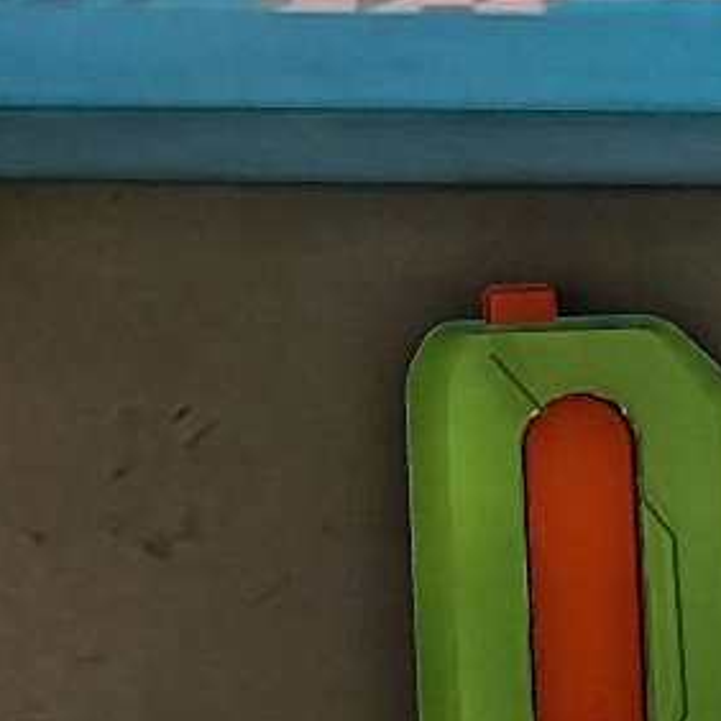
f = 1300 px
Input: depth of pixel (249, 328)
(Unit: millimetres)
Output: 156
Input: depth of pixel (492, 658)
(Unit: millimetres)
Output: 139
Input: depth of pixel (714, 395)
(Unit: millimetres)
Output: 135
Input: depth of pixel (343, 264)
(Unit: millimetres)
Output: 155
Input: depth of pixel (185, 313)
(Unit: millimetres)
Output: 157
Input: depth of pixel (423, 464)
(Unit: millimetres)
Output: 140
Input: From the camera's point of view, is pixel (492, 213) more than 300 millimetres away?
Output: no
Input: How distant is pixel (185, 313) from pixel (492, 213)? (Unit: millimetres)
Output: 38
